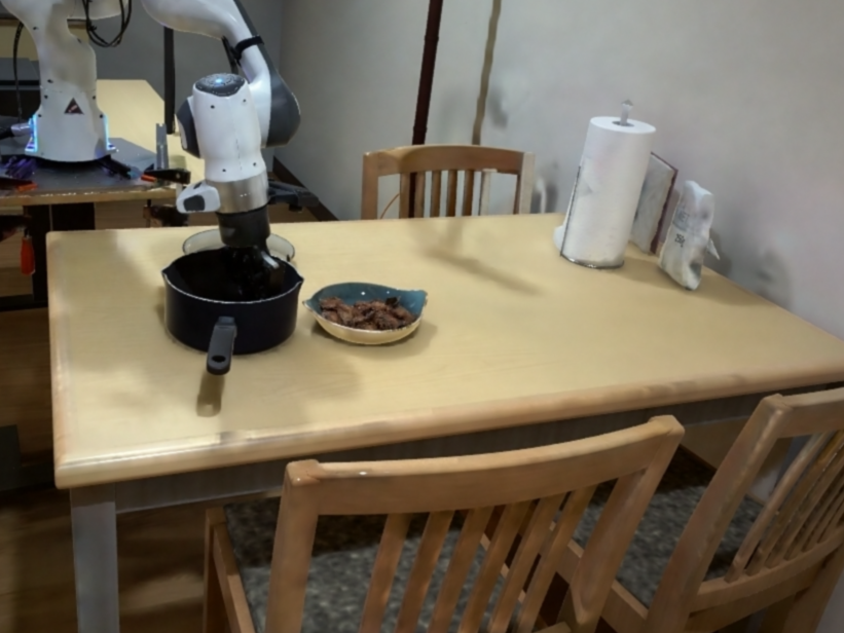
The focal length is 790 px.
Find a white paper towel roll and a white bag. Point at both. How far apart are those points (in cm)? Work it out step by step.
White paper towel roll: pixel (612, 176), depth ≈ 152.1 cm
White bag: pixel (679, 261), depth ≈ 154.7 cm
Offset in the image plane ≈ 21.6 cm
Depth offset = 154.7 − 152.1 = 2.6 cm
Total distance = √(offset in the image plane² + depth offset²) = √(21.6² + 2.6²) = 21.8 cm
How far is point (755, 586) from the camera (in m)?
1.218
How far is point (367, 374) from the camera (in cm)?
114.2
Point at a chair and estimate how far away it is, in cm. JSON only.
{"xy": [429, 607], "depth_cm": 118.5}
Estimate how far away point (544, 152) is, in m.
2.205
